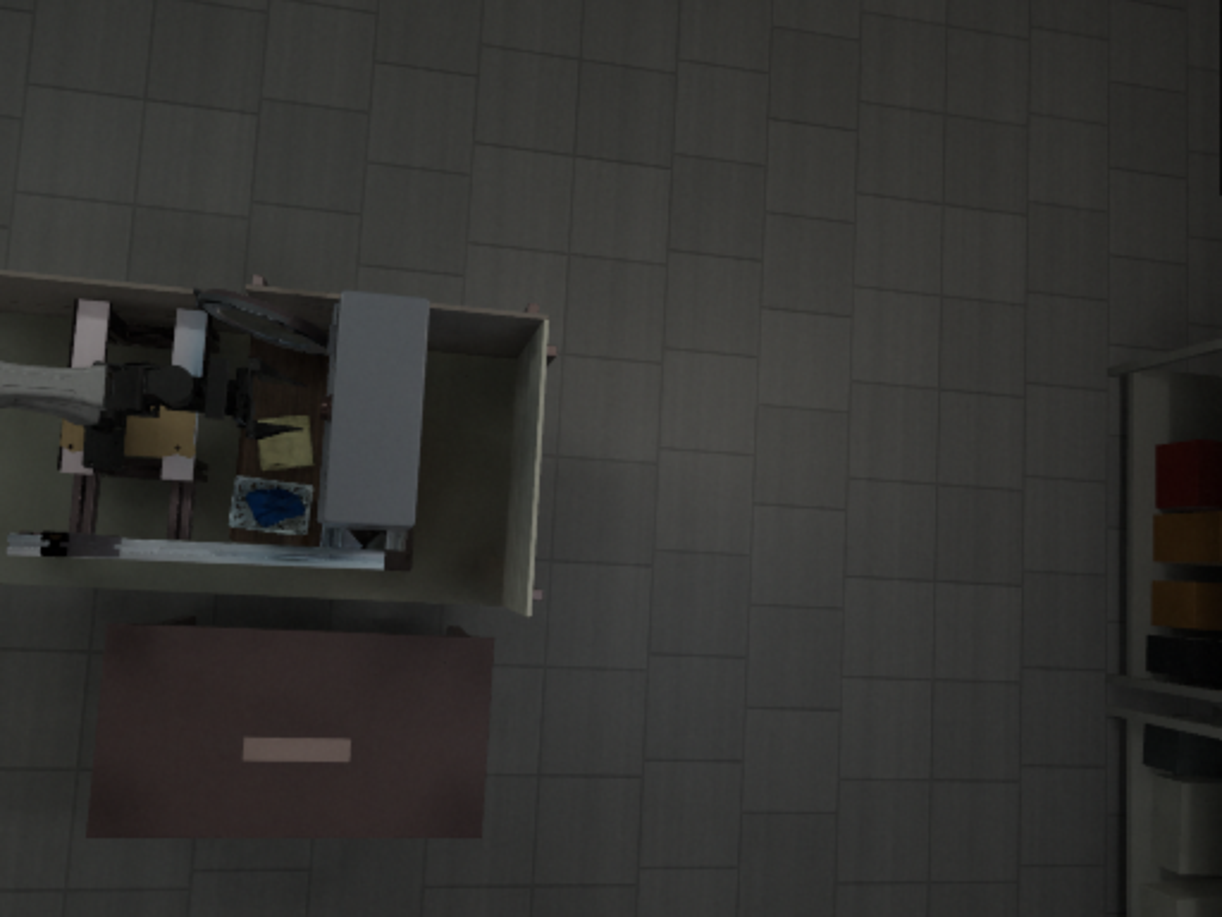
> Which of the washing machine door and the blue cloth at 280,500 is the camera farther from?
The blue cloth is further away.
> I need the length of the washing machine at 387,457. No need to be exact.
Roughly 0.4 m.
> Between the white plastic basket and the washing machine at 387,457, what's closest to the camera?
Pretty sure it's the washing machine.
